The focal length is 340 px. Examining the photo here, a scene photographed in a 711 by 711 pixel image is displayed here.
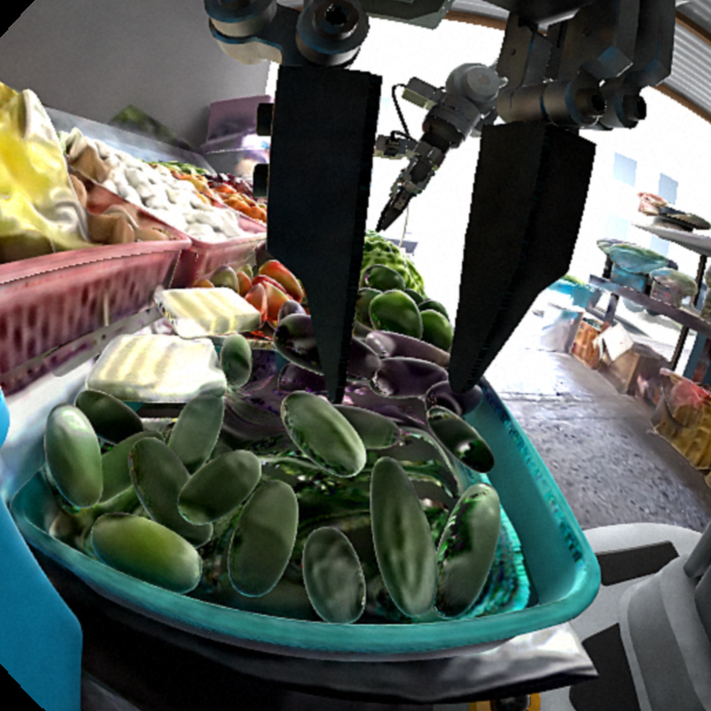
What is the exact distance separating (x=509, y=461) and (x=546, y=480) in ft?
0.16

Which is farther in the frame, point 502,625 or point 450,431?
point 450,431

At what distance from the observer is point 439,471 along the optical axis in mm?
214

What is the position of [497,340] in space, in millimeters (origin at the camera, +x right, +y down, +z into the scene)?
(28, -3, 64)

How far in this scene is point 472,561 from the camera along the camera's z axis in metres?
0.13

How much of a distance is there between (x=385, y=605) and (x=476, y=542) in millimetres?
61

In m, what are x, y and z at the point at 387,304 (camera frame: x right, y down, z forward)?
(0.037, -0.060, 0.397)

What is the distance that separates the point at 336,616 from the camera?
0.12 metres

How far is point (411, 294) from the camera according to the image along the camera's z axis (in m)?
0.52

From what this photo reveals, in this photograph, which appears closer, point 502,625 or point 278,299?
point 502,625

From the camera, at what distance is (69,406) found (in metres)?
0.16

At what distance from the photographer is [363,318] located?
1.550 feet

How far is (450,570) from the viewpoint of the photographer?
13.2 cm

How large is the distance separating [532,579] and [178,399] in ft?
0.84

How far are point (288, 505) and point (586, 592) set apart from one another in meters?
0.14

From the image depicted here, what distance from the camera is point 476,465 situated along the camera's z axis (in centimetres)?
20.1

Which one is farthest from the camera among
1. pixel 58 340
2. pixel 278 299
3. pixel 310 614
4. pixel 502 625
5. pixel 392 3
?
pixel 278 299
